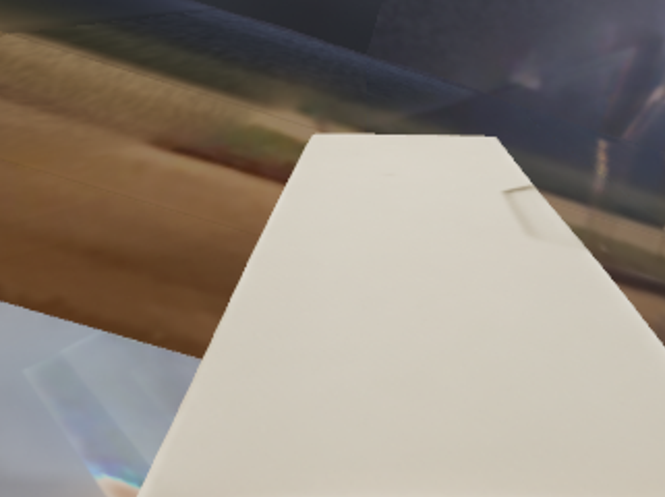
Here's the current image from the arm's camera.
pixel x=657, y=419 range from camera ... 4.0 inches
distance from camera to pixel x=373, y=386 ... 4.4 inches
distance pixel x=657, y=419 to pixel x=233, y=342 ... 2.2 inches
